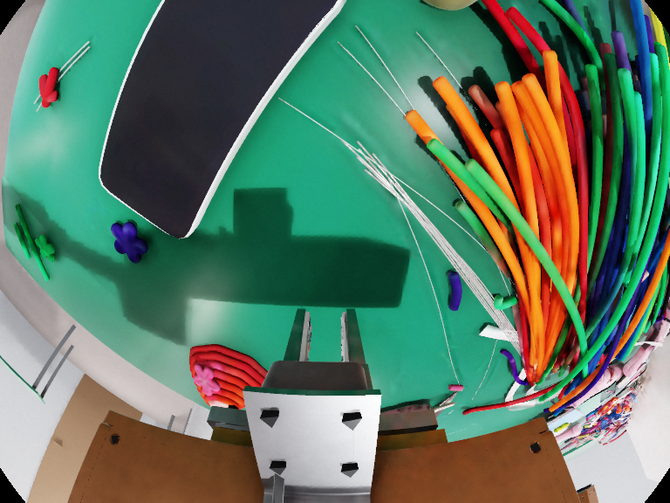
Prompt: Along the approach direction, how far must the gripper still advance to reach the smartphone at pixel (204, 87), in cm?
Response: 1.0 cm

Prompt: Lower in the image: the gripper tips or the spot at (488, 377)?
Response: The spot at (488, 377)

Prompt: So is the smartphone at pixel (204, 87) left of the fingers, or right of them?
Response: Left

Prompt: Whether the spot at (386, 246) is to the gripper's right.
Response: Yes

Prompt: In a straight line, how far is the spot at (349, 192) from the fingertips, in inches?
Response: 2.7 in

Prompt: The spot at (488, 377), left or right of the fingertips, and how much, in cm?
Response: Right 16.2 cm

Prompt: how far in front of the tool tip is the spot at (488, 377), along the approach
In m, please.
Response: 0.031 m

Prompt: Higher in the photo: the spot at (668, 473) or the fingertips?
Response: The fingertips

